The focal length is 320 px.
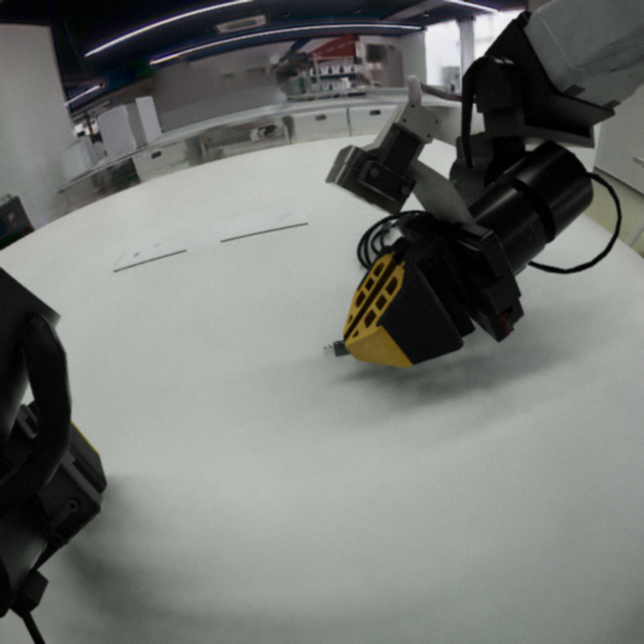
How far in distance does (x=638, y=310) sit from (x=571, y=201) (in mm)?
207

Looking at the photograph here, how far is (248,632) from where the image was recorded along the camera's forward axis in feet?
0.329

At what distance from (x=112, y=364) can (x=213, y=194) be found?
414 mm

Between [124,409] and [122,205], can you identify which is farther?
[122,205]

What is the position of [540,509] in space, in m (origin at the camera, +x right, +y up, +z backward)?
(0.124, -0.106, -0.126)

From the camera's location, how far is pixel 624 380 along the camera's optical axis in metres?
0.169

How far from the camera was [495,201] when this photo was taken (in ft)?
0.518

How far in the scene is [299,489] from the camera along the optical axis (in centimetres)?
16.1

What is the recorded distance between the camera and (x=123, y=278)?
36.2 cm

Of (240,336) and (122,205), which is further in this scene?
(122,205)

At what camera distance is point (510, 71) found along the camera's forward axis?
0.117m

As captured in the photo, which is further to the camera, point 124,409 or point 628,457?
point 124,409

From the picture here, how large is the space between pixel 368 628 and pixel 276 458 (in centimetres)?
11.2

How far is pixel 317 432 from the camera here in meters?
0.187

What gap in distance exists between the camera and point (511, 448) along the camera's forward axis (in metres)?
0.158

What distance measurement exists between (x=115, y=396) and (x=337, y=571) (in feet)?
0.700

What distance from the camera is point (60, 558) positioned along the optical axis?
4.61 inches

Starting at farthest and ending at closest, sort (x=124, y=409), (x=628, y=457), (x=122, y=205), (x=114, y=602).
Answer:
1. (x=122, y=205)
2. (x=124, y=409)
3. (x=628, y=457)
4. (x=114, y=602)

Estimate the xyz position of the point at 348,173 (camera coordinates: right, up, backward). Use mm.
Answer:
(13, 75, -147)

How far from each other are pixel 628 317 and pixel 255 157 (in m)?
0.839

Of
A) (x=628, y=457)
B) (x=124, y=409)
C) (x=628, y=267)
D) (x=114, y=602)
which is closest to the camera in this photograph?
(x=114, y=602)

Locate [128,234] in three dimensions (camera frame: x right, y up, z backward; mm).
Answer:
(-347, 156, -478)

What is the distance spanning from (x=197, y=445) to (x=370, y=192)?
0.185m
